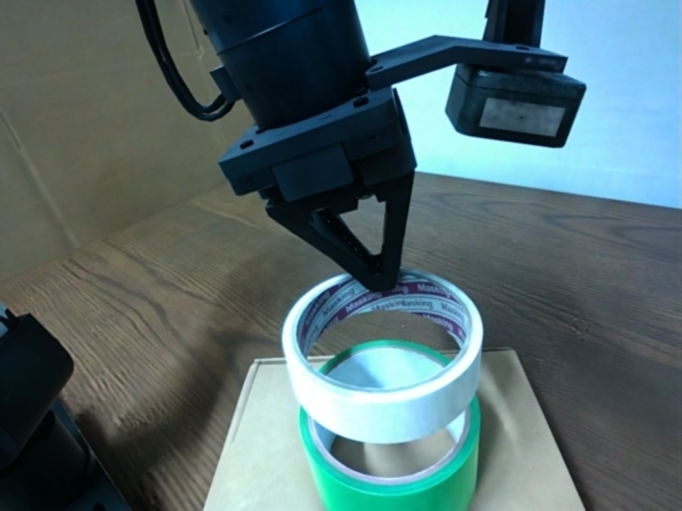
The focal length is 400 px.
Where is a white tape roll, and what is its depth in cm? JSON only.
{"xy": [358, 407], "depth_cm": 14.8}
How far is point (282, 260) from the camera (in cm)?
63.0
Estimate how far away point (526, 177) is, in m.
0.73
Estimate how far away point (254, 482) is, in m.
0.23
